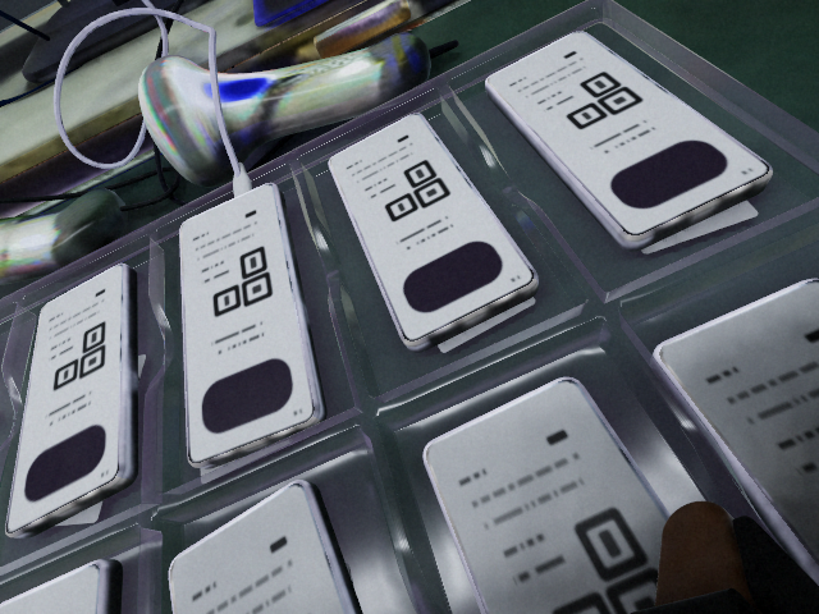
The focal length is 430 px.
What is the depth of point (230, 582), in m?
0.15
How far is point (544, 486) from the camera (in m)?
0.14
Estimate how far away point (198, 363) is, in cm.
19.8
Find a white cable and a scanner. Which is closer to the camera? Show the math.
White cable: pixel (59, 82), depth ≈ 29.3 cm
Scanner: pixel (369, 83), depth ≈ 24.5 cm
Comparison: 24.5 < 29.3
Closer to the camera: scanner
